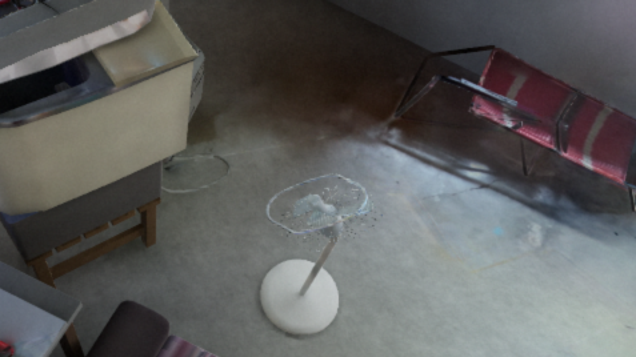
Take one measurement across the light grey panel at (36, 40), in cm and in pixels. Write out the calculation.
True span ≈ 17.6 cm
Edges: (24, 8), (47, 69)
Span in the image = sqrt((47 - 24)^2 + (69 - 8)^2) = 65 px
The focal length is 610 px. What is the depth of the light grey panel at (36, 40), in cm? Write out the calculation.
Distance from the camera = focal length * true span / span in the image = 610 * 17.6 / 65 = 165.2 cm
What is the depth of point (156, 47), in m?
1.795
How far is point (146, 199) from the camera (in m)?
2.447
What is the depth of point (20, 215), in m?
2.037
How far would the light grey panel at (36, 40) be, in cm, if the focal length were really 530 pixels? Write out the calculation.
Distance from the camera = focal length * true span / span in the image = 530 * 17.6 / 65 = 143.5 cm
